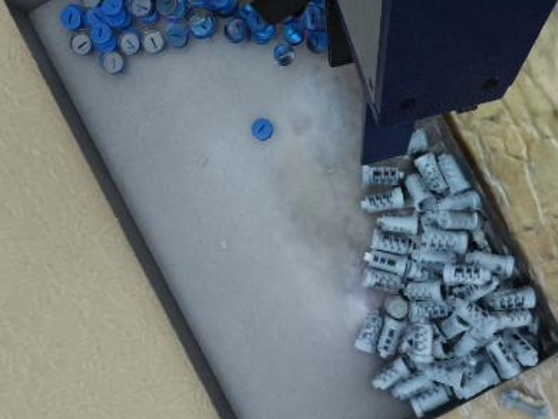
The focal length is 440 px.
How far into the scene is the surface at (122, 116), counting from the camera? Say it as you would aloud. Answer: four hundred four millimetres
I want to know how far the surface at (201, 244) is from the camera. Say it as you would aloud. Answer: three hundred eighty-one millimetres
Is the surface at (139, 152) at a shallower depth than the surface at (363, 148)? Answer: no
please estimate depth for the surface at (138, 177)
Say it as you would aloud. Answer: three hundred ninety-six millimetres
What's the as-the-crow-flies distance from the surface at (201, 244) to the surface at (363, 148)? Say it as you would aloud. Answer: one hundred ninety-five millimetres
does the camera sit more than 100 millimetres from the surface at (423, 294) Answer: yes
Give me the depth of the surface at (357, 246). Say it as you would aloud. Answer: three hundred fifty-six millimetres
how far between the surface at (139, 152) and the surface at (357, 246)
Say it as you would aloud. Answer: two hundred millimetres
